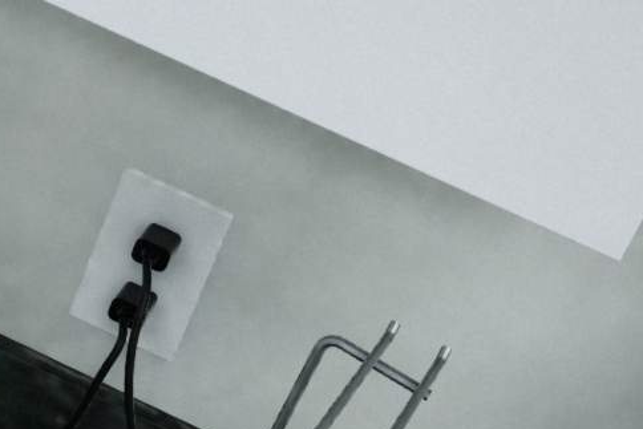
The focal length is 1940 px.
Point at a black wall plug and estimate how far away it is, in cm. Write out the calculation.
Location: (152, 247)
Edges: (138, 238), (173, 256)
Size in the image = sqrt((173 - 138)**2 + (256 - 238)**2) = 39 px
True size ~ 2.5 cm
Depth = focal length * true size / size in the image = 1940 * 2.5 / 39 = 124.4 cm
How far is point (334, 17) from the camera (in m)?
0.83
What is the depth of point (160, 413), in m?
1.29
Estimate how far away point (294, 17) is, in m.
0.84
